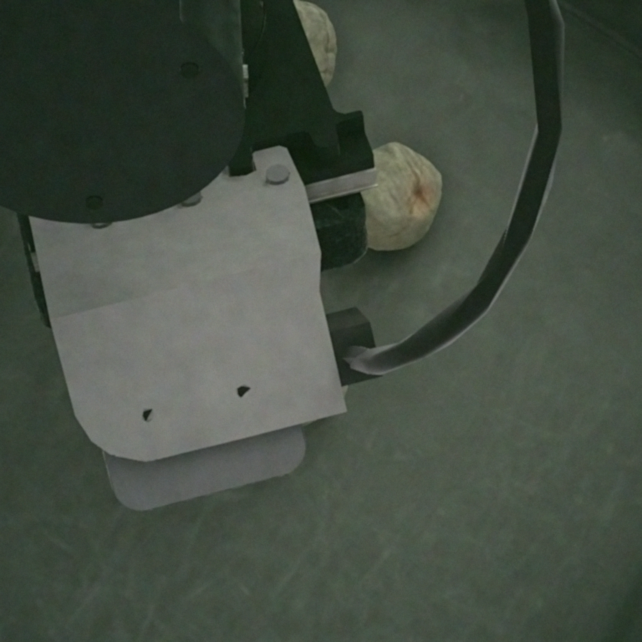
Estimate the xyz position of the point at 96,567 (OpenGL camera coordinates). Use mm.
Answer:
(-62, -68, -603)

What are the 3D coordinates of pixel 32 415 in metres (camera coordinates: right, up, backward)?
(-0.081, -0.026, -0.612)

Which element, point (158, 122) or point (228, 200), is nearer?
point (158, 122)

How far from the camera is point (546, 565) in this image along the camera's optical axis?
0.609 meters

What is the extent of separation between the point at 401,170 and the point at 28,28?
9.71 inches

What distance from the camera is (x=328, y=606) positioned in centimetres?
60.4

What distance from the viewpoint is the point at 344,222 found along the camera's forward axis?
0.498 m

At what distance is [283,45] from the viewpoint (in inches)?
20.12

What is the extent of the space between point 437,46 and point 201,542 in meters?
0.161

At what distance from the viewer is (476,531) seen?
61.1 cm

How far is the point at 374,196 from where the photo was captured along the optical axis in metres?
0.603

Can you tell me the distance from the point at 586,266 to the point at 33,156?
0.267m

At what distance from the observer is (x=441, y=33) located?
64.3 centimetres

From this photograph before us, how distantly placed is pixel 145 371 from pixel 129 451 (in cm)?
1.7

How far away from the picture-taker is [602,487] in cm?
61.5

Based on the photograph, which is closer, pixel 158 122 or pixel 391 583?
pixel 158 122

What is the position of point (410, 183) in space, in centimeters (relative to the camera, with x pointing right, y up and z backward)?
(2.5, 3.8, -60.8)

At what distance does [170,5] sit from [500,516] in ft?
0.906

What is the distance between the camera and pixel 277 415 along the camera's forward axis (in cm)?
45.8

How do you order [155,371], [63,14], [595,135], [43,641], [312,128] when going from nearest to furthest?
[63,14] < [155,371] < [312,128] < [43,641] < [595,135]

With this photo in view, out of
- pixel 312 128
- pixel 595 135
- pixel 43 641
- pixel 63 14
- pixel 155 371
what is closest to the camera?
pixel 63 14

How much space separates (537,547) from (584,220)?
0.096 metres

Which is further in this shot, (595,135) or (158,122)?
(595,135)
